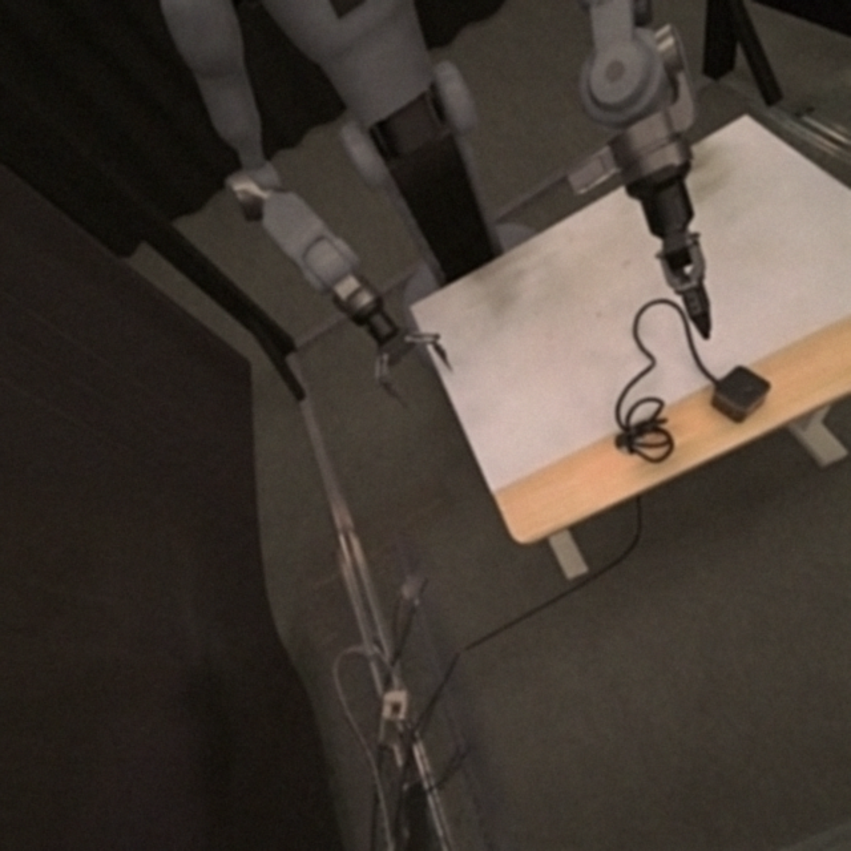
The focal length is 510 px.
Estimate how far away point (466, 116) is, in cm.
103.9
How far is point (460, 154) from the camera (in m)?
1.12
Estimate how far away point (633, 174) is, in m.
0.58
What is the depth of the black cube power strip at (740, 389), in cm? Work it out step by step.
Physical span: about 7.8 cm
Opposite edges: (724, 414), (752, 372)
Span in the image = sqrt((752 - 724)^2 + (414 - 372)^2) = 50 px
Distance from the camera = focal length * physical span / span in the image = 510 * 7.8 / 50 = 79.6 cm
